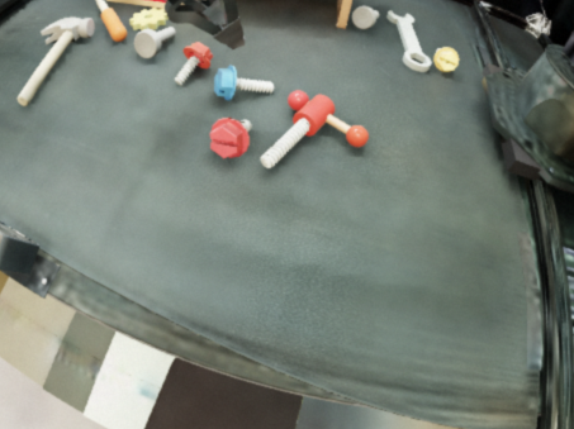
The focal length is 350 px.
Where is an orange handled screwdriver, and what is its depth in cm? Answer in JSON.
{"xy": [113, 29], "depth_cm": 37.1}
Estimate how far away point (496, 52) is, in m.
0.483
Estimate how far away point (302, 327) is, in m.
0.216
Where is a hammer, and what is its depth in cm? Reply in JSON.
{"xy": [65, 31], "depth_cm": 36.0}
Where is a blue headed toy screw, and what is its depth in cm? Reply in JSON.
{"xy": [228, 85], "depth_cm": 31.8}
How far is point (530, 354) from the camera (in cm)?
21.3
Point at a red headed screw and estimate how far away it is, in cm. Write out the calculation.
Location: (231, 137)
Endpoints: (210, 135), (249, 141)
Apparent size = sqrt((249 - 210)**2 + (141 - 135)**2) = 39 px
Physical size ~ 3.2 cm
Depth = focal length * physical size / apparent size = 350 * 3.2 / 39 = 28.7 cm
